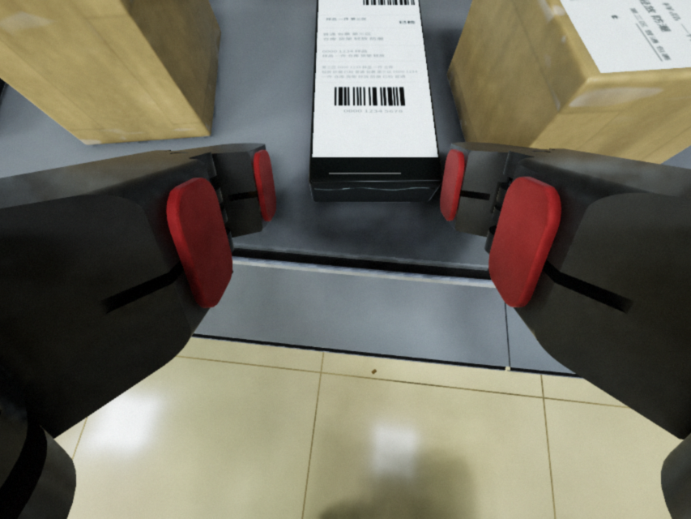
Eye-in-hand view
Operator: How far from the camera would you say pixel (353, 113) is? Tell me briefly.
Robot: About 16.5 centimetres.
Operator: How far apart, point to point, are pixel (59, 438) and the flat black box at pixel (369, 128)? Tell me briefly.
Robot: Straight line: 108.1 centimetres.
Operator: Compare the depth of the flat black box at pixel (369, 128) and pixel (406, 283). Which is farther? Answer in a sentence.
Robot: It would be pixel (406, 283).
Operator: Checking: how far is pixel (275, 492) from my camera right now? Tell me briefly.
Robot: Around 65.2 centimetres.
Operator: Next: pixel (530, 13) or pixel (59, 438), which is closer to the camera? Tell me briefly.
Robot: Pixel (530, 13), by the look of it.
